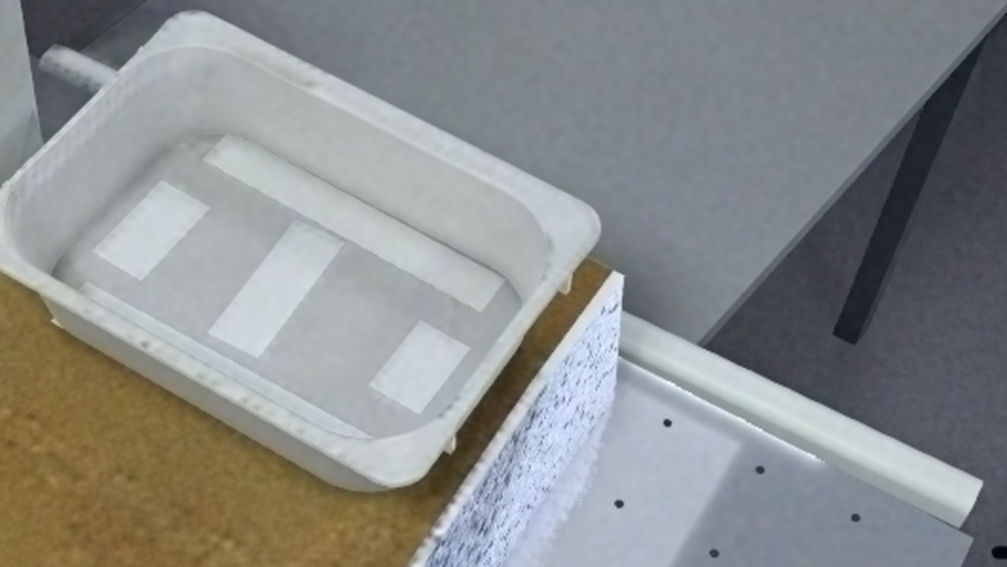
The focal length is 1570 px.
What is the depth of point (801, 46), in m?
1.717
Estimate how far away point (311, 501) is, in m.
1.191
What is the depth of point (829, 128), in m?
1.658
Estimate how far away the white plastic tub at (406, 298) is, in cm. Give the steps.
True size ≈ 28.9 cm
Opposite edges: (185, 399), (363, 91)
Size in the image = √((363 - 185)² + (399 - 91)²) = 356 px
Distance from the camera = focal length × true size / size in the image = 1570 × 28.9 / 356 = 127.5 cm
